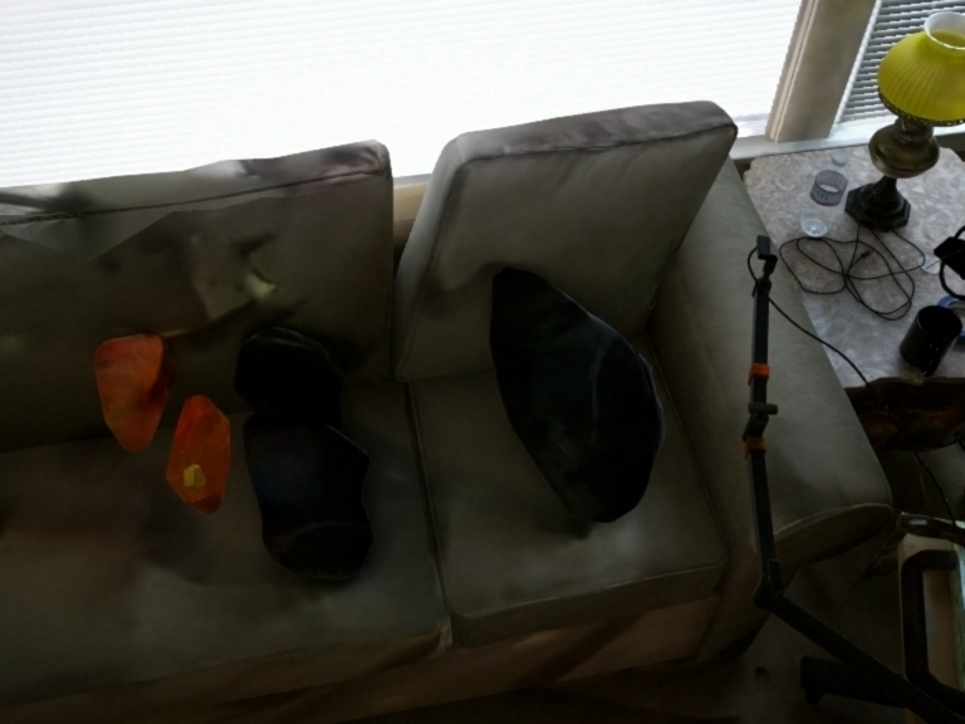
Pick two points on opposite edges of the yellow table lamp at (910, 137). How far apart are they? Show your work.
Real size ≈ 45.7 cm
Opposite edges: (887, 232), (941, 12)
Size in pixels = √((941 − 887)² + (232 − 12)²) = 227 px
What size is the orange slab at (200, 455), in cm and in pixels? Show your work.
Real size ≈ 17.5 cm
Opposite edges: (190, 505), (212, 403)
Size in pixels = √((212 − 190)² + (505 − 403)²) = 104 px
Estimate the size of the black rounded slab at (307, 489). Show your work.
Real size ≈ 26.2 cm
Opposite edges: (305, 426), (312, 575)
Size in pixels = √((312 − 305)² + (575 − 426)²) = 149 px
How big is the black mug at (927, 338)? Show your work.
Real size ≈ 12.4 cm
Opposite edges: (911, 365), (948, 308)
Size in pixels = √((948 − 911)² + (365 − 308)²) = 68 px
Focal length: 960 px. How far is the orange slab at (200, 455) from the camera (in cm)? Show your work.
Distance from the camera = focal length × real size / size in pixels = 960 × 17.5 / 104 = 161.5 cm
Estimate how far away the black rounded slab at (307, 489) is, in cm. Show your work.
Distance from the camera = focal length × real size / size in pixels = 960 × 26.2 / 149 = 168.8 cm
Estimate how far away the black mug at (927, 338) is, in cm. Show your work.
Distance from the camera = focal length × real size / size in pixels = 960 × 12.4 / 68 = 175.1 cm
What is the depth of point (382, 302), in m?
1.782
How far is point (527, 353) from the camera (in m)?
1.653
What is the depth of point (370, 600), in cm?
163.2
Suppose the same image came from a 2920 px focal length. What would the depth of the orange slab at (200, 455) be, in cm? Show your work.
Distance from the camera = focal length × real size / size in pixels = 2920 × 17.5 / 104 = 491.3 cm
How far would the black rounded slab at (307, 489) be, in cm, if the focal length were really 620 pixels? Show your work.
Distance from the camera = focal length × real size / size in pixels = 620 × 26.2 / 149 = 109.0 cm
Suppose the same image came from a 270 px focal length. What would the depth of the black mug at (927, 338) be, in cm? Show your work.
Distance from the camera = focal length × real size / size in pixels = 270 × 12.4 / 68 = 49.2 cm
